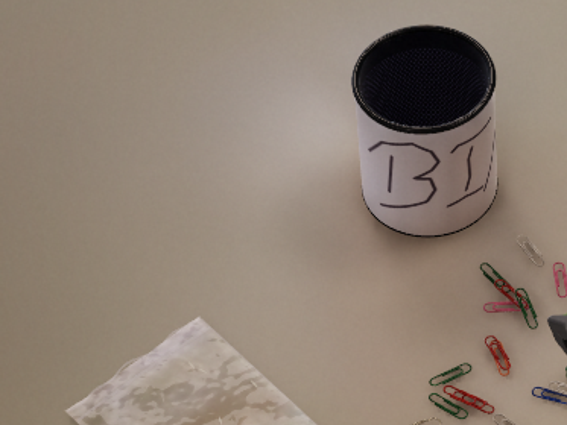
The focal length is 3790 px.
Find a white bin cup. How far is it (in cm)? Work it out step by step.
Location: (402, 96)
Endpoints: (421, 24), (427, 238)
Span in pixels = √((427 - 421)² + (238 - 24)²) = 214 px
Actual span ≈ 12.9 cm
Distance from the camera = focal length × actual span / span in pixels = 3790 × 12.9 / 214 = 228.5 cm
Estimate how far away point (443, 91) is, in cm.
229.5
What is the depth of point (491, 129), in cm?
224.5
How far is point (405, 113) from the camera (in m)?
2.31
